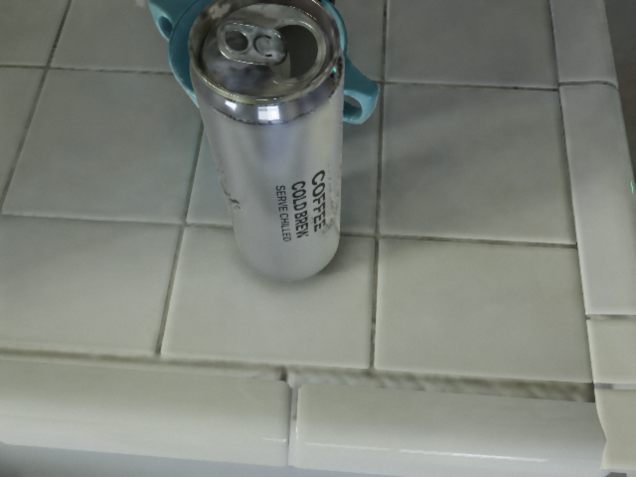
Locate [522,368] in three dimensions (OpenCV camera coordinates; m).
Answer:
(0.105, 0.067, 0.331)

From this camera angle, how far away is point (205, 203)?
14.90 inches

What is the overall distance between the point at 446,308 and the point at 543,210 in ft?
0.281

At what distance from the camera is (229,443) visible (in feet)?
1.060

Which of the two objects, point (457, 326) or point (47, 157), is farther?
point (47, 157)

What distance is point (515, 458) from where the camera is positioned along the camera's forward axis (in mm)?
314

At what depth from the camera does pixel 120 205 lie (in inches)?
14.91

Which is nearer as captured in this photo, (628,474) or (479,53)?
(628,474)

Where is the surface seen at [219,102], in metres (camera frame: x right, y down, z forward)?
(-0.034, -0.047, 0.224)

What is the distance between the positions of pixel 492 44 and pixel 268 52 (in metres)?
0.252

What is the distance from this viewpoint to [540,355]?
334 mm

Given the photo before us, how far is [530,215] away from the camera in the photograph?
1.218 feet

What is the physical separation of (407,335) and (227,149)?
15.1 centimetres

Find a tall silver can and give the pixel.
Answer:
(294, 144)

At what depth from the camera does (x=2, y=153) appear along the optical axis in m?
0.397

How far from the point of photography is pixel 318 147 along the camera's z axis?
248 millimetres

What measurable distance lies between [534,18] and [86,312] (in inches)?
13.60

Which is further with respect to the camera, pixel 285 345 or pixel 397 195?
pixel 397 195
